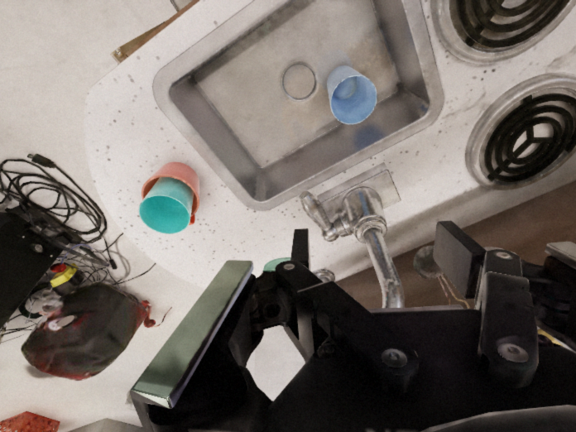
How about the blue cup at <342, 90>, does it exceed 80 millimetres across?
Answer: Nope
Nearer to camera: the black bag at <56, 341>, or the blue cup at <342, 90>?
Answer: The blue cup
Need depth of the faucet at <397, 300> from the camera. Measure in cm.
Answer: 27.4 centimetres
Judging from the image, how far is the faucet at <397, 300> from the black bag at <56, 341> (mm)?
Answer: 1206 millimetres
